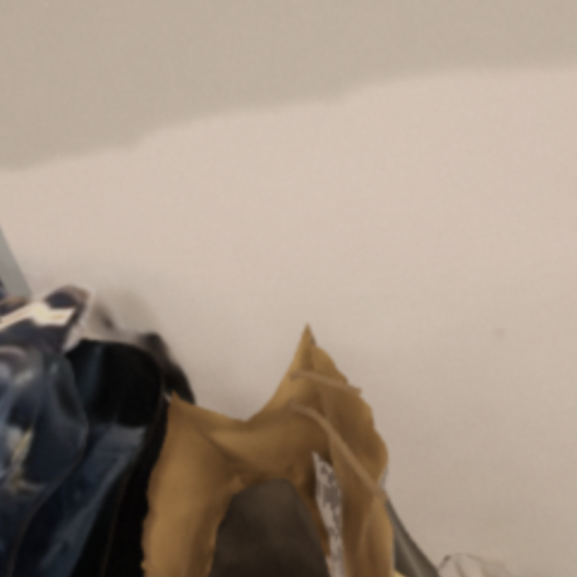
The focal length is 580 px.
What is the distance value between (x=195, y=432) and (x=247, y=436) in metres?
0.028

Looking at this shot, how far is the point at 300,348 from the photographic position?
0.249 metres

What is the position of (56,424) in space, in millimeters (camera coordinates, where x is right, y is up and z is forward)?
(-83, -47, 191)

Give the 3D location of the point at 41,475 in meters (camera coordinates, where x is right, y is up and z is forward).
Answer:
(-0.084, -0.060, 0.176)

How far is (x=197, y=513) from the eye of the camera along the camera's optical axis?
0.268 m

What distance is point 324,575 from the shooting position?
0.837 feet

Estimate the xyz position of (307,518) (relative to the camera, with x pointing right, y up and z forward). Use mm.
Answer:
(8, -118, 283)

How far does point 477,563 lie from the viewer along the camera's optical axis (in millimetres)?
378

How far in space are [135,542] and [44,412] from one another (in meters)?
0.070

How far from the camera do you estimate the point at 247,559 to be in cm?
26.1

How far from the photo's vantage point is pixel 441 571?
0.379 meters

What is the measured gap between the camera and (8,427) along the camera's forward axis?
174 millimetres

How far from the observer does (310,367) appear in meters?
0.261

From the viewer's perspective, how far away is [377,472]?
0.694 feet
